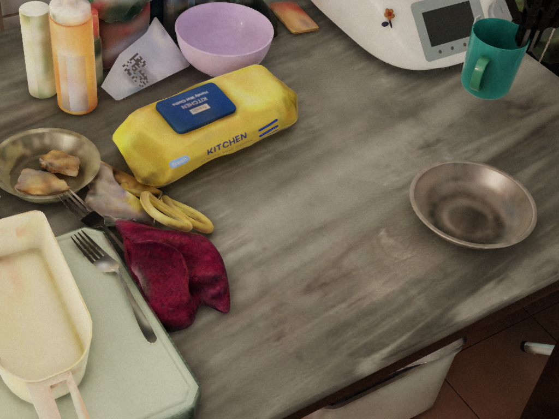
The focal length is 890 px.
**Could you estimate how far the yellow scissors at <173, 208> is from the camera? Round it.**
About 1.1 meters

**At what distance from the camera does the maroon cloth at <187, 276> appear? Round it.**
About 1.0 meters

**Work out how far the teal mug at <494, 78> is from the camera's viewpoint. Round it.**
About 1.3 meters

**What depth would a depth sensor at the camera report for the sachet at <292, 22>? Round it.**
About 1.5 meters

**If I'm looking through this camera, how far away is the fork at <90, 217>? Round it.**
About 1.1 meters

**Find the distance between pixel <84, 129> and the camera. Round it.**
About 1.3 meters

